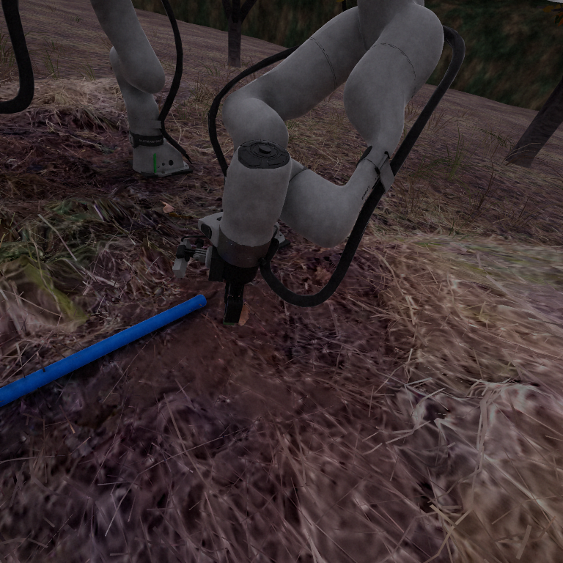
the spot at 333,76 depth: 54.7 centimetres.
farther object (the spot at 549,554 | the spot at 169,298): The spot at 169,298.
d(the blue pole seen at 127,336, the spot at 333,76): 67.7 centimetres.
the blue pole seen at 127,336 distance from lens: 49.6 centimetres.
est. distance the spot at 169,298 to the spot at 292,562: 50.9 centimetres.
